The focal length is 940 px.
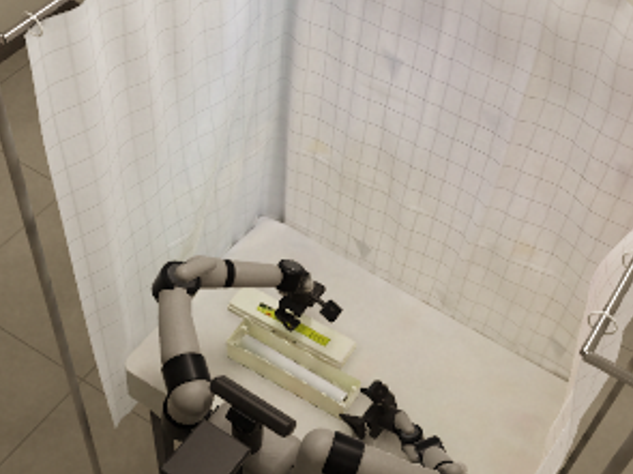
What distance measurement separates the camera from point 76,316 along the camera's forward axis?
10.779 feet

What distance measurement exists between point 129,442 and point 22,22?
182.3cm

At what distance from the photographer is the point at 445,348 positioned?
7.921 feet

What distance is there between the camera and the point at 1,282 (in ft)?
11.011

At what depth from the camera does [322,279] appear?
2.529 meters

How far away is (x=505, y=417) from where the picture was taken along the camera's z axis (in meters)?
2.296

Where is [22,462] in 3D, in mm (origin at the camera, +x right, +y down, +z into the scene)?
(-904, 697, 2932)

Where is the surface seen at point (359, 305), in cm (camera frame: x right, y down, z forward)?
(11.5, 18.3, 248.3)

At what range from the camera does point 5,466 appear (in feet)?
9.579

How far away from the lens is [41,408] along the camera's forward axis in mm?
3053

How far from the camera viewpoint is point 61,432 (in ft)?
9.856

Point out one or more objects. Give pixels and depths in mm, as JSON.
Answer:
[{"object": "long white cylinder", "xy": [262, 348], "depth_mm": 2329}]
